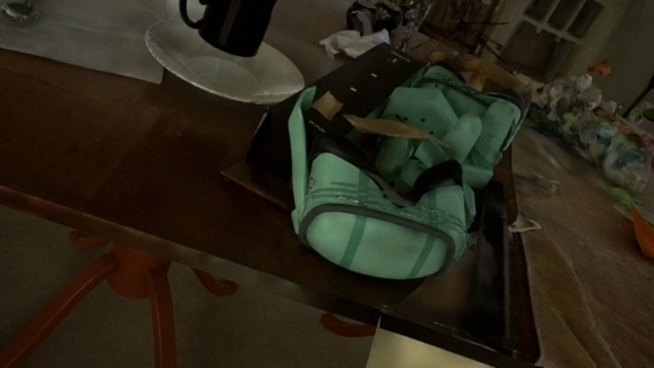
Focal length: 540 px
[INFO] range delta the metal decoration near (419, 13) minus the flat black case near (481, 319): 496mm
[INFO] the flowers near (600, 133) camera distance: 973mm
[INFO] estimated 3D distance, the flowers near (600, 133) to the flat black case near (481, 319): 604mm
